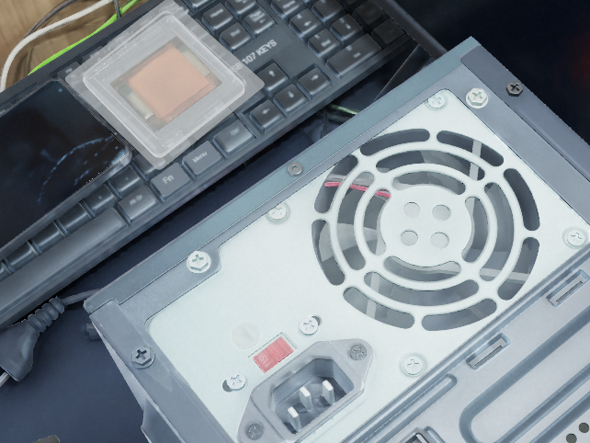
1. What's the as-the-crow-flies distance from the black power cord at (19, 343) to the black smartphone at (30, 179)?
roughly 9.6 cm
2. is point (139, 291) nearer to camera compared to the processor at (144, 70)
yes
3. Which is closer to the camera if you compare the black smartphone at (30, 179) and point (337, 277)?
point (337, 277)
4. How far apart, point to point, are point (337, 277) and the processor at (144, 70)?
roughly 29.6 cm
